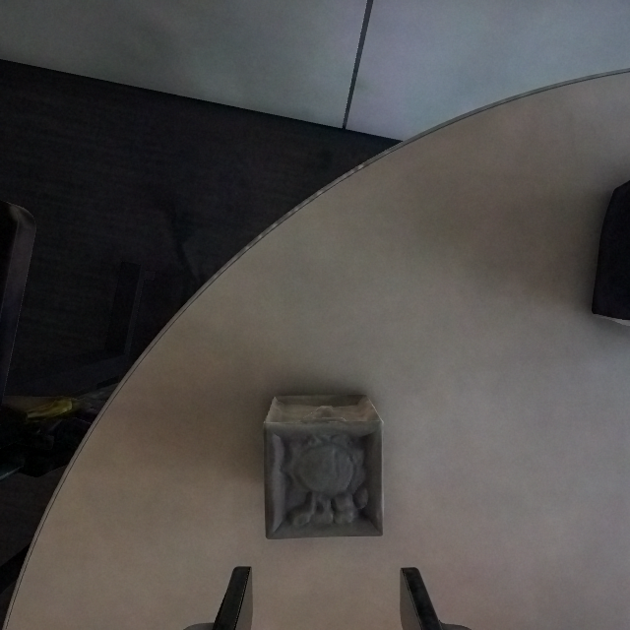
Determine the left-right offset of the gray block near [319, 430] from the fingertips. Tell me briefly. I'd say 0.2 cm to the left.
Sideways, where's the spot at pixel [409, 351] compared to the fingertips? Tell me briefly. 5.1 cm to the right, more or less.
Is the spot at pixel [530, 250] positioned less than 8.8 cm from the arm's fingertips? No.
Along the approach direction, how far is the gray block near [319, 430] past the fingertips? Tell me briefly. Roughly 2.4 cm.
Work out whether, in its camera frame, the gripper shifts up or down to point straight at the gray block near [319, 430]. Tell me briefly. Move up in the image.
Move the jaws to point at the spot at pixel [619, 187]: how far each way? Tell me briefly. That's 16.7 cm to the right and 17.7 cm up.
